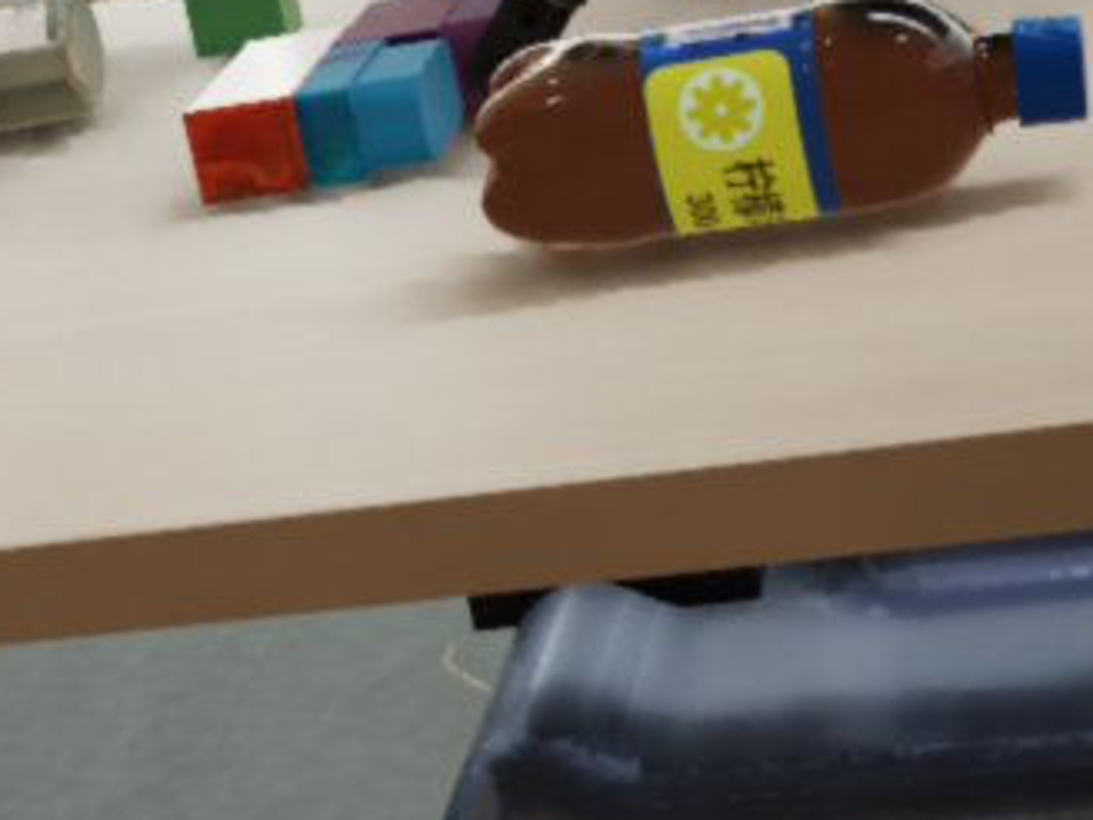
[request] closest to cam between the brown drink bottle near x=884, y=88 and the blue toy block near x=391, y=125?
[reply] brown drink bottle
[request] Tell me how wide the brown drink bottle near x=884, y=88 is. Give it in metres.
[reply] 0.056
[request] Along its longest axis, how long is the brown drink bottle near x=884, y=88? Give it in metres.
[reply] 0.142
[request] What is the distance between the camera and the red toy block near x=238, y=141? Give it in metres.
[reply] 1.067
